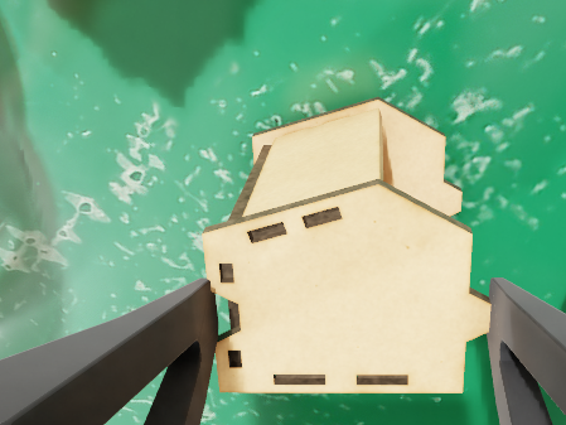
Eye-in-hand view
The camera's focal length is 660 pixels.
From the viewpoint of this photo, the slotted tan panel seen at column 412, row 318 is 0.14m away.
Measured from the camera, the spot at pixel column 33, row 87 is 0.20m away.
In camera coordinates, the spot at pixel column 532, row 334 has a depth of 0.10m.
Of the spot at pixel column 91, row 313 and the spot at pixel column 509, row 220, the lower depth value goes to the spot at pixel column 509, row 220.
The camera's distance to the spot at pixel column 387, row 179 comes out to 0.19m.
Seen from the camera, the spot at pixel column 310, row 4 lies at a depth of 0.17m.
